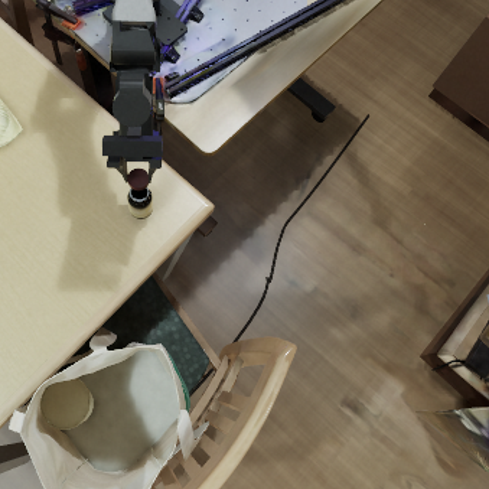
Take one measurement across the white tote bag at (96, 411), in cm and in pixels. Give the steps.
Physical span ≈ 25.3 cm
Edges: (59, 372), (158, 474)
Span in the image = √((158 − 59)² + (474 − 372)²) = 142 px
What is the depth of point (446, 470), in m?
1.67
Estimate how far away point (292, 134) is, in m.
2.09
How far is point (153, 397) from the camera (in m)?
1.28
